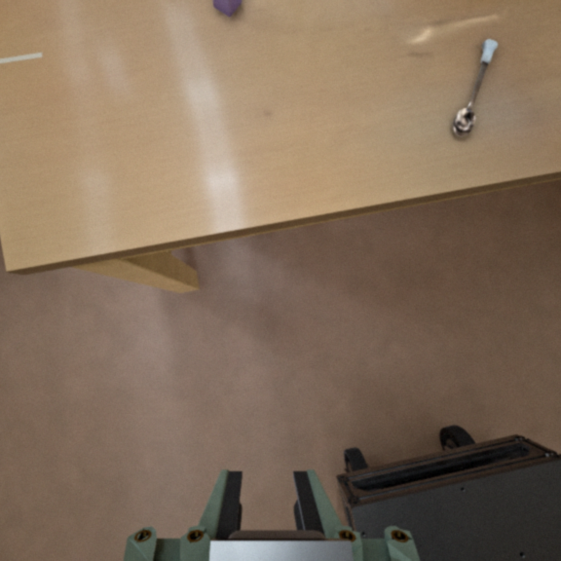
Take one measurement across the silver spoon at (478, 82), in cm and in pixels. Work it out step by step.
True size ~ 14.1 cm
Edge pixels: (458, 136), (495, 40)
Size in pixels = sqrt((495 - 458)**2 + (136 - 40)**2) = 103 px
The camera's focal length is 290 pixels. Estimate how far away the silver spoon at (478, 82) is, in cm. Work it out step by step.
Depth = focal length * true size / size in pixels = 290 * 14.1 / 103 = 39.7 cm
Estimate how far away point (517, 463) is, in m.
0.716
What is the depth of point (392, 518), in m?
0.673
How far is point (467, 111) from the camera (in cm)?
38.1
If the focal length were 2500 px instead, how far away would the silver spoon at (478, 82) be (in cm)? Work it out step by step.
Depth = focal length * true size / size in pixels = 2500 * 14.1 / 103 = 342.2 cm
